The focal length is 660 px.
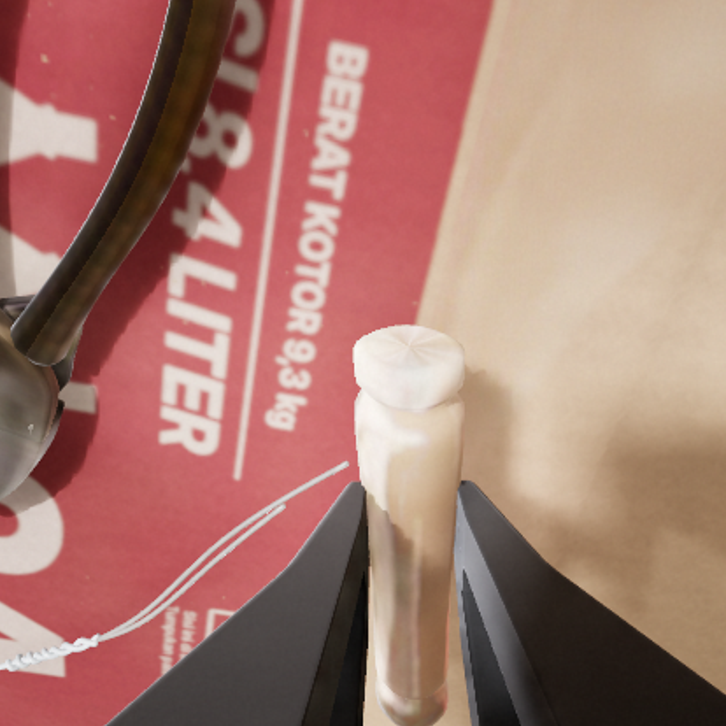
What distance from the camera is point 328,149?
11.6 cm

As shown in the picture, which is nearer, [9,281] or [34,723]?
[9,281]

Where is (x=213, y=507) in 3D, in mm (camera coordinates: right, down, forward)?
(-35, 34, 158)

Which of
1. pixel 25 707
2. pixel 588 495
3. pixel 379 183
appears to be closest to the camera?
pixel 379 183

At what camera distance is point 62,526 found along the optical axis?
0.163m

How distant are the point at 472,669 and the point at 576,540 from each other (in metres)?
0.074

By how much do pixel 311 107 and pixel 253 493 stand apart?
0.088 m

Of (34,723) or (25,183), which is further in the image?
(34,723)

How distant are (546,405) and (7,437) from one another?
0.112m

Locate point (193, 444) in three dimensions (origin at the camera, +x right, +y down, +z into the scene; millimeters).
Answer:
(-38, 18, 149)

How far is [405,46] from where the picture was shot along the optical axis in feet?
0.351

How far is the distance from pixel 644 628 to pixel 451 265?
117 millimetres

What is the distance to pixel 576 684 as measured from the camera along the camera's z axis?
5.6 cm

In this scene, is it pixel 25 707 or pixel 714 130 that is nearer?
pixel 714 130

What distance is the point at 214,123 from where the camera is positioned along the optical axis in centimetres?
11.5

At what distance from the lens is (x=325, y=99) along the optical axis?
0.112 m

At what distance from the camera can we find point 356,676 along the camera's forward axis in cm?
9.6

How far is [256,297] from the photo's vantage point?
5.15 inches

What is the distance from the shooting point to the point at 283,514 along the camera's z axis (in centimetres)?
15.8

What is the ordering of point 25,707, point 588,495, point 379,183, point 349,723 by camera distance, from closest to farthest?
point 349,723, point 379,183, point 588,495, point 25,707

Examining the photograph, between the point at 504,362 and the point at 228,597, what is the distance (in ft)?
0.313

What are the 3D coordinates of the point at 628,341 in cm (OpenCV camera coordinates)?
(5.4, -0.4, 13.1)

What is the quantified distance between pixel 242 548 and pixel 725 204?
0.131 m
